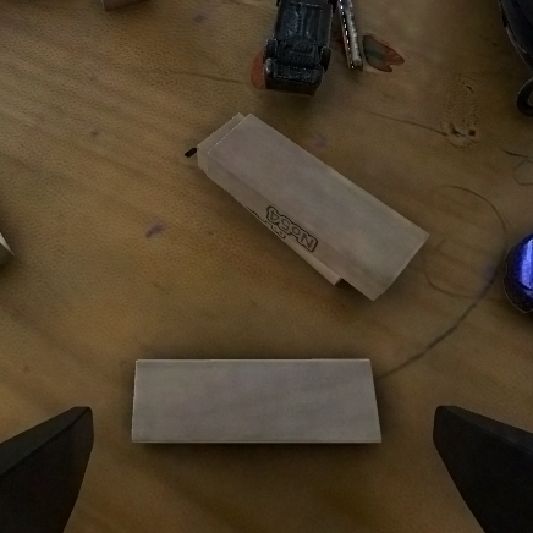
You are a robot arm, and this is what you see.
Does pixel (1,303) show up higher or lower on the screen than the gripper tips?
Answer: higher
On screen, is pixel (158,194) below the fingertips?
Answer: no
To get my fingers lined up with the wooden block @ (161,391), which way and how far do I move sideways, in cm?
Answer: left by 2.9
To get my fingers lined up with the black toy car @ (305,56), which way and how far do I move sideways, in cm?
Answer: right by 2.4
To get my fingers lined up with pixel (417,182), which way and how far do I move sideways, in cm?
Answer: right by 7.2
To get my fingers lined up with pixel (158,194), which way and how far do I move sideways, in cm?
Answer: left by 3.6
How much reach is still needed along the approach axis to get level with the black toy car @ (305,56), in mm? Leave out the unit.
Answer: 89
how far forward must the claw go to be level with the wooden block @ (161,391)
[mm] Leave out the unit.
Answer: 24
